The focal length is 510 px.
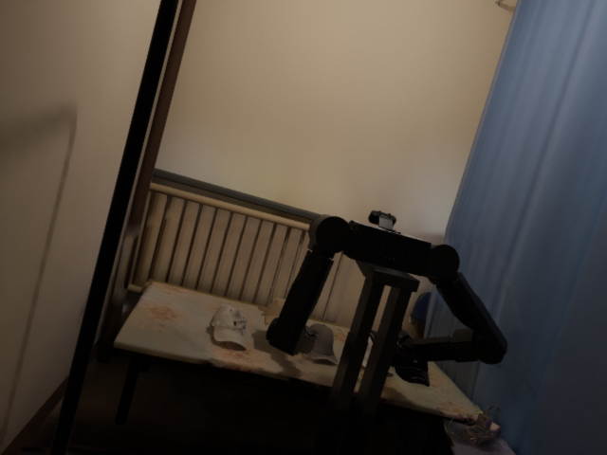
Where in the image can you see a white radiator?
(206, 277)

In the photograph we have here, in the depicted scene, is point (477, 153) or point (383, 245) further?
point (477, 153)

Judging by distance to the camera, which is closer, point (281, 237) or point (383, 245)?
point (383, 245)

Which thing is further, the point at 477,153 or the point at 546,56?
the point at 477,153

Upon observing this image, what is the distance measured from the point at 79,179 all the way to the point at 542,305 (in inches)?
70.26

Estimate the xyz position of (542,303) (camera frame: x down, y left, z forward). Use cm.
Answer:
(29.7, -92.8, 199.0)

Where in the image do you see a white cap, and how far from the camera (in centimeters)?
(222,319), 213.7 centimeters

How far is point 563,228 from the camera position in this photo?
1978 mm

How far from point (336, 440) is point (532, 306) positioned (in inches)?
38.36

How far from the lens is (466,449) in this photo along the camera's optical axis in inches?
71.99

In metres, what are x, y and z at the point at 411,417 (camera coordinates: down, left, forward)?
(0.767, -0.434, 2.062)

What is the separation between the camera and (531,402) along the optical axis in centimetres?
191.5

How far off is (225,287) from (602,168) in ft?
6.282

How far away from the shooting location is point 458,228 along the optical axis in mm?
2651

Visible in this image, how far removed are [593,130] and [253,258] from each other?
1747 millimetres

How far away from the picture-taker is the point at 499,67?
2.676 meters

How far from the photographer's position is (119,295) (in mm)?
2740

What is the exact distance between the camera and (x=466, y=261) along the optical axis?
254.4cm

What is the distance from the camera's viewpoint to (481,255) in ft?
7.995
